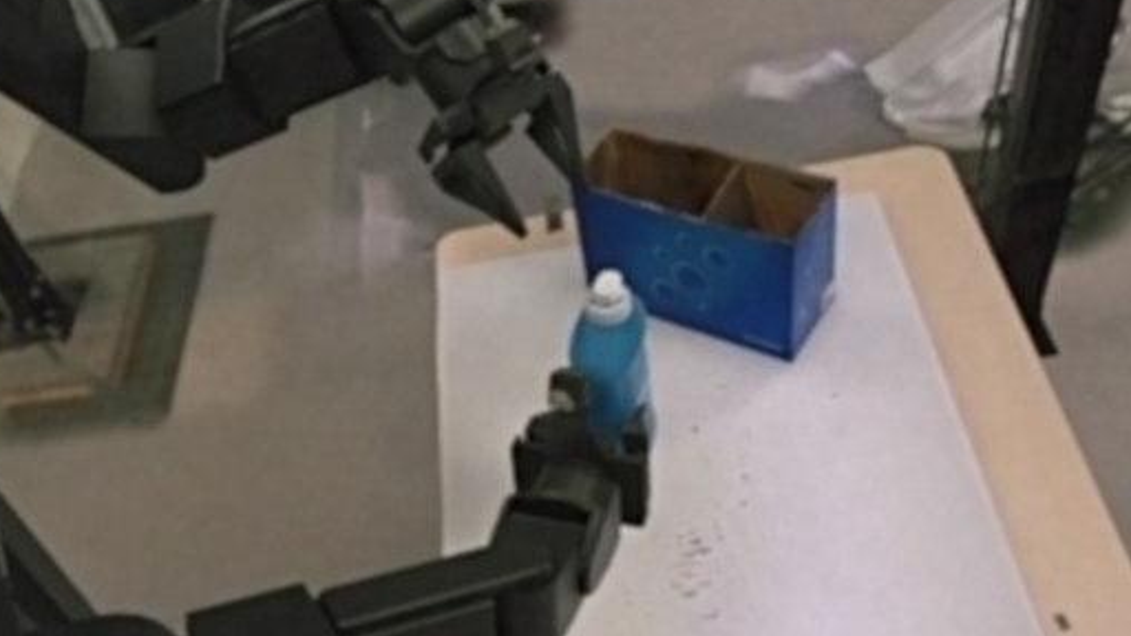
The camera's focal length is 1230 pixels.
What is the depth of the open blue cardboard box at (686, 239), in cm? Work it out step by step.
True span ≈ 26.9 cm
Endpoints: (574, 213), (834, 275)
Span in pixels = √((834 − 574)² + (275 − 213)²) = 267 px
Depth = focal length × true span / span in pixels = 1230 × 26.9 / 267 = 123.9 cm
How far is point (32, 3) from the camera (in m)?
0.920
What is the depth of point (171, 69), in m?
1.022
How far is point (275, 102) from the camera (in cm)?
100.2
